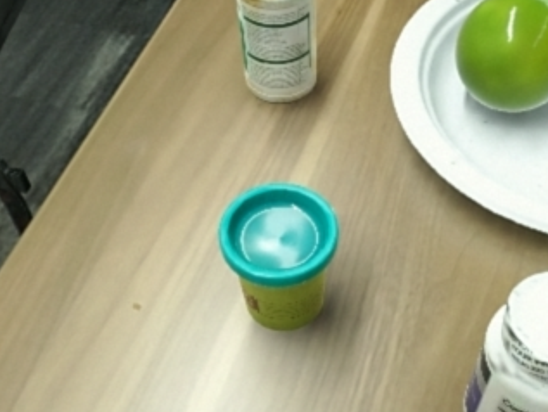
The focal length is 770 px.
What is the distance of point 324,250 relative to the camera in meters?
0.31

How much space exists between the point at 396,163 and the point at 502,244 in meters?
0.07

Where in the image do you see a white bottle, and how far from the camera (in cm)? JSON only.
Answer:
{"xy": [291, 12], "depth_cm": 39.8}

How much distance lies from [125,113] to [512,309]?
0.27 meters

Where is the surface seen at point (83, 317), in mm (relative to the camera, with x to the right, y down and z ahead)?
(-90, 54, 366)

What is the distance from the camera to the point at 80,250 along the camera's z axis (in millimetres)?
391

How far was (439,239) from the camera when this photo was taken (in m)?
0.38

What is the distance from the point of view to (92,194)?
41.4cm

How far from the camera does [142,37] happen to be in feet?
7.11

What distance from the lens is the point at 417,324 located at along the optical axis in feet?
1.16

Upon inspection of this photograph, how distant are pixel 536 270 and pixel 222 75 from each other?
21.7 cm

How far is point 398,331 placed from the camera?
352mm

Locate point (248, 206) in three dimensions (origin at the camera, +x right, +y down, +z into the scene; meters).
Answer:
(-0.011, 0.001, 0.336)

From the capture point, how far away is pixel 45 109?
6.582 feet
